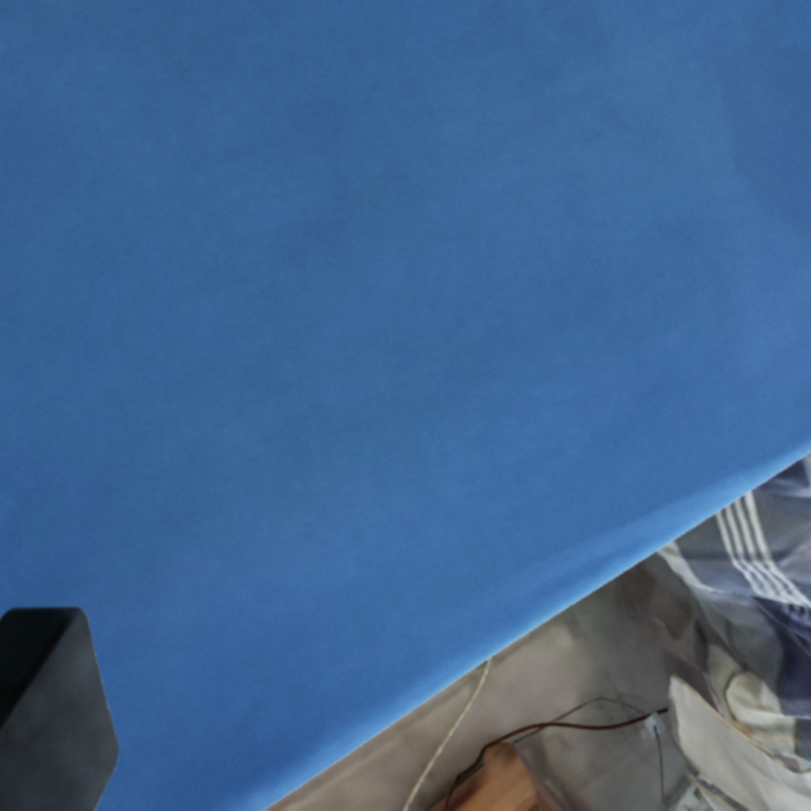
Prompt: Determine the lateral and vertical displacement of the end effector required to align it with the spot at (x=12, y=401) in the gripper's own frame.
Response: 140mm left / 41mm down

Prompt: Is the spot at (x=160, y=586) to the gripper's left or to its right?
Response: left

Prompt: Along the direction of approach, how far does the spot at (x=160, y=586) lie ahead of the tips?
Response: approx. 139mm

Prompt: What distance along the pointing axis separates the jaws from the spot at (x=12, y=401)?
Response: approx. 140mm

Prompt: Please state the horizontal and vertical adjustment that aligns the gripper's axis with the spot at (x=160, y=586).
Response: 109mm left / 102mm down

